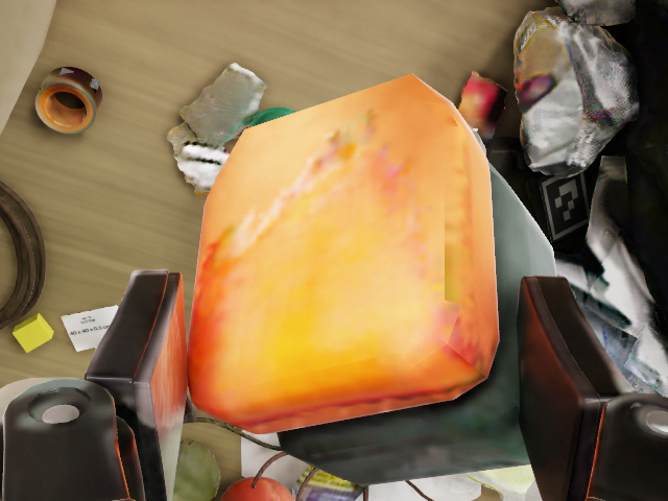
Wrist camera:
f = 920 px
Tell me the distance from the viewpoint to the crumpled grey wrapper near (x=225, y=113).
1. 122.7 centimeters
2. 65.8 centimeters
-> 2.
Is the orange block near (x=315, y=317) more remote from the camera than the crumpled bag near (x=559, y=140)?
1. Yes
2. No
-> 2.
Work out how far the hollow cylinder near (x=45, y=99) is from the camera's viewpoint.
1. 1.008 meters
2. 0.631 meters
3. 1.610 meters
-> 2.
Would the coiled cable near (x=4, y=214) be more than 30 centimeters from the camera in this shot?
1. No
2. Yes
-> 2.
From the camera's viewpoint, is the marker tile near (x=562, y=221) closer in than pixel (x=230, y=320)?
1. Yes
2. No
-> 2.
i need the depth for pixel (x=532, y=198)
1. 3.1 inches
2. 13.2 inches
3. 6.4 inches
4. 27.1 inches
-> 4.
